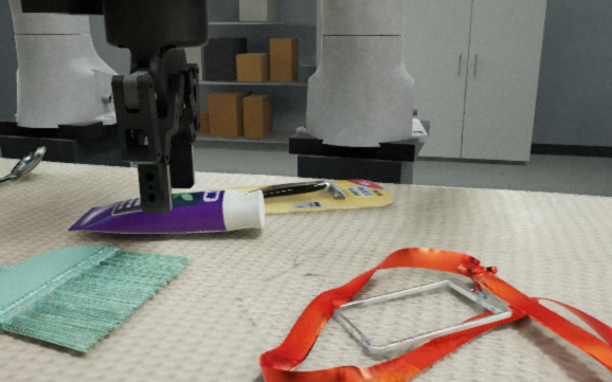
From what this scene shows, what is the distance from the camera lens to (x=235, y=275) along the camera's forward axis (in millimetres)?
389

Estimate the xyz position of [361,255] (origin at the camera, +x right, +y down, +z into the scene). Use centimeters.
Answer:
(4.2, 4.8, 42.2)

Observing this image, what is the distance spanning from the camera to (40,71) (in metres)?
0.864

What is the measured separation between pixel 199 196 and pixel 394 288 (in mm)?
177

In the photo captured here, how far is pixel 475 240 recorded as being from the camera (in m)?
0.452

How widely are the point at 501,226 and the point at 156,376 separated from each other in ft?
1.058

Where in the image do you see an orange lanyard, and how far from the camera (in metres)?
[420, 308], 0.330 metres

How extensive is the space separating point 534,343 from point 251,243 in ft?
0.729

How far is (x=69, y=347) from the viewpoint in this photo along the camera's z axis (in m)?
0.295

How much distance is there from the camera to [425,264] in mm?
388

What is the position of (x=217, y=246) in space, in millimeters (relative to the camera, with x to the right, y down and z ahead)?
(-69, 43, 442)

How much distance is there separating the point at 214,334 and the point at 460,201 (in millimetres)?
322

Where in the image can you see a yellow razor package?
(335, 197)

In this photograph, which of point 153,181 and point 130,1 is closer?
point 130,1

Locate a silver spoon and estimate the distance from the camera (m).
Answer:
[30,165], 0.648 m

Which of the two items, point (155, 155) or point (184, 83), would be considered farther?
point (184, 83)

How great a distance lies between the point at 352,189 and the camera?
0.584 metres

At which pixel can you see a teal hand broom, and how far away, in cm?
(76, 309), 33.2 cm

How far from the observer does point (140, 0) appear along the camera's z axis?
1.252ft

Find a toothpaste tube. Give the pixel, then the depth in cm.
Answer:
(208, 216), 44.8 cm

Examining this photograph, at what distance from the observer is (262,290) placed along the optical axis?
1.202 feet

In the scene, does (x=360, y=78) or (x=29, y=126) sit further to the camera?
(x=29, y=126)
